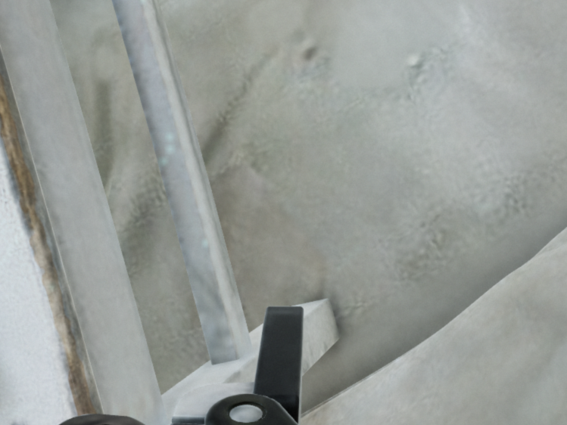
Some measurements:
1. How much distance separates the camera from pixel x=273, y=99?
51.1 cm, roughly.
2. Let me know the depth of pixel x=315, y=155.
It's 50.7 cm away.
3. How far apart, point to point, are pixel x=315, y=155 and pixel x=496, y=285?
About 14.2 cm, straight-line.
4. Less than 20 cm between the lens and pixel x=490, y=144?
No.
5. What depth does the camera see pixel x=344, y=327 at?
Pixel x=344, y=327 sits about 51.4 cm away.
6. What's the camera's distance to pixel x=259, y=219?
The camera is 52.0 cm from pixel x=259, y=219.
